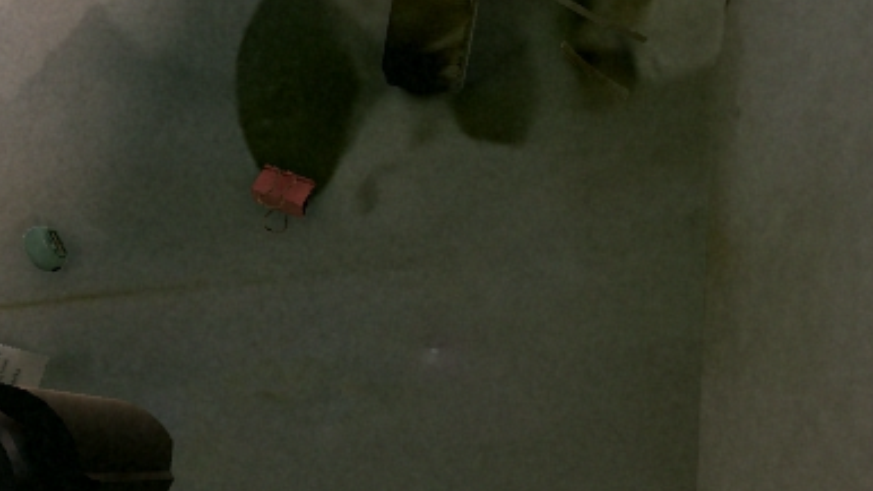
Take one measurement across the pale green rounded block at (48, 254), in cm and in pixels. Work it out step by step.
Real span ≈ 3.6 cm
Opposite edges: (33, 228), (57, 271)
Span in pixels = √((57 - 33)² + (271 - 228)²) = 49 px
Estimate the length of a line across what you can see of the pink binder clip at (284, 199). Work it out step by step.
Real span ≈ 4.5 cm
Opposite edges: (251, 189), (307, 207)
Span in pixels = √((307 - 251)² + (207 - 189)²) = 59 px
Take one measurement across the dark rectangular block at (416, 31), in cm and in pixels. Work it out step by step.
Real span ≈ 6.2 cm
Opposite edges: (387, 27), (470, 41)
Span in pixels = √((470 - 387)² + (41 - 27)²) = 84 px
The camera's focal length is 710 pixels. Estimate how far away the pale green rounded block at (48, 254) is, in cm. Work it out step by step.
Depth = focal length · real span / span in pixels = 710 · 3.6 / 49 = 52.2 cm
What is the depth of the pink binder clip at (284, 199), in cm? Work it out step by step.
Depth = focal length · real span / span in pixels = 710 · 4.5 / 59 = 54.2 cm
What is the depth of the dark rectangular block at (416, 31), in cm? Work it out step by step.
Depth = focal length · real span / span in pixels = 710 · 6.2 / 84 = 52.4 cm
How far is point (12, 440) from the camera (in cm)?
28.5
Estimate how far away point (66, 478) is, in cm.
29.7
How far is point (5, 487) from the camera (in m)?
0.279
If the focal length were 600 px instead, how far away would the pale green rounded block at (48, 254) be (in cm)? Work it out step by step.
Depth = focal length · real span / span in pixels = 600 · 3.6 / 49 = 44.1 cm
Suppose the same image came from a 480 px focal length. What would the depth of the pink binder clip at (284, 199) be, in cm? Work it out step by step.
Depth = focal length · real span / span in pixels = 480 · 4.5 / 59 = 36.6 cm
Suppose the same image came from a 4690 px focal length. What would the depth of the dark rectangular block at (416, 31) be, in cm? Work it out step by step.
Depth = focal length · real span / span in pixels = 4690 · 6.2 / 84 = 346.2 cm
